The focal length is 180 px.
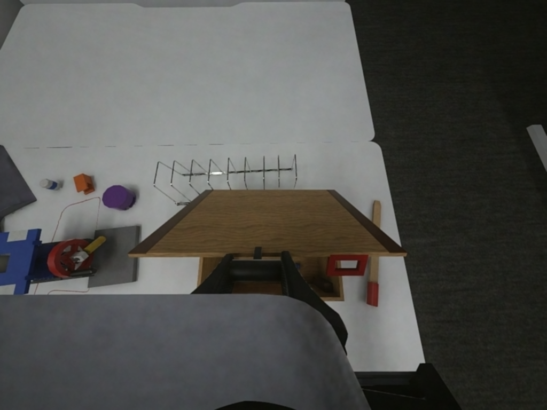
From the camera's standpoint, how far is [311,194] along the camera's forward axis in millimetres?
303

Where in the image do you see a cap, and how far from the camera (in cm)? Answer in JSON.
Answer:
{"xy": [115, 202], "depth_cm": 42.9}

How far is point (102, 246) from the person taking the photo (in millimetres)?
421

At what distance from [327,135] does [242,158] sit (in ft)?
0.84

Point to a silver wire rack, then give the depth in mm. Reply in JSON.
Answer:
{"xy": [200, 174], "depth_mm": 480}

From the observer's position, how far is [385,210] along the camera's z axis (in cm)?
46.2

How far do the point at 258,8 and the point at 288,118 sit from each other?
49.0 centimetres

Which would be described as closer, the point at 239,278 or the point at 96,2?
the point at 239,278

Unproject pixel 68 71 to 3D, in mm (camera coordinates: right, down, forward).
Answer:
(-660, -430, 571)

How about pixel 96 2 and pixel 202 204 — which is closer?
pixel 202 204

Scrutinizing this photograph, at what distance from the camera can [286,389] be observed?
0.042 ft

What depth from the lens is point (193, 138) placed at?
513 millimetres

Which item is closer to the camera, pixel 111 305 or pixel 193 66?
pixel 111 305

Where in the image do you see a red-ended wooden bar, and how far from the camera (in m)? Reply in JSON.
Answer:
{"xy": [374, 299], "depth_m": 0.387}

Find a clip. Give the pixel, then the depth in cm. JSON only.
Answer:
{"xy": [83, 184], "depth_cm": 45.0}

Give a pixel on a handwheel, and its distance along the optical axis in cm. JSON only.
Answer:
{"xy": [56, 263], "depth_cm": 32.1}

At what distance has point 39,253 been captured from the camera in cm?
34.5

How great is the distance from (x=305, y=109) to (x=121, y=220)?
593 millimetres

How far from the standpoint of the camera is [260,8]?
2.147 feet

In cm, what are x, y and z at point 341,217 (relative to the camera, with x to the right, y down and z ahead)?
(8.4, 1.5, 21.8)

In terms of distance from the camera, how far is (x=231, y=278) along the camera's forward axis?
0.13 metres

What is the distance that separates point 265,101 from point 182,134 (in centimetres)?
26.8
